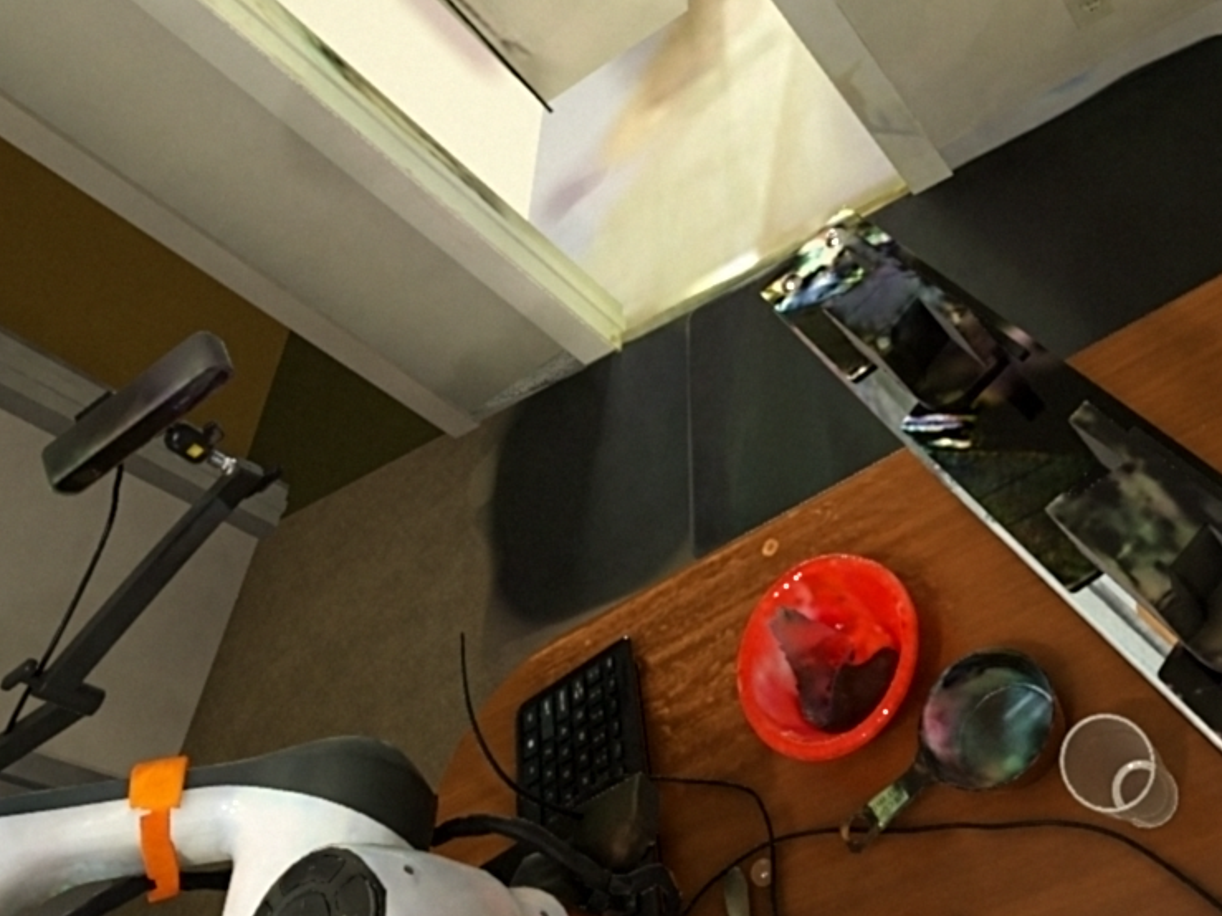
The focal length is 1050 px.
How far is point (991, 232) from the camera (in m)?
2.017
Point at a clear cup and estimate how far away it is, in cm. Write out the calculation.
Position in the image: (1097, 746)
Opposite edges: (1077, 724), (1155, 824)
Span in pixels = √((1155 − 1077)² + (824 − 724)²) = 127 px
True span ≈ 7.0 cm
Depth = focal length × true span / span in pixels = 1050 × 7.0 / 127 = 57.9 cm
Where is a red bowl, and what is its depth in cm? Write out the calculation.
Position in the image: (870, 587)
Opposite edges: (780, 752), (874, 562)
Span in pixels = √((874 − 780)² + (752 − 562)²) = 212 px
True span ≈ 14.5 cm
Depth = focal length × true span / span in pixels = 1050 × 14.5 / 212 = 71.8 cm
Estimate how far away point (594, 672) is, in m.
0.895
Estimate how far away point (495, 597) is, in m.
2.290
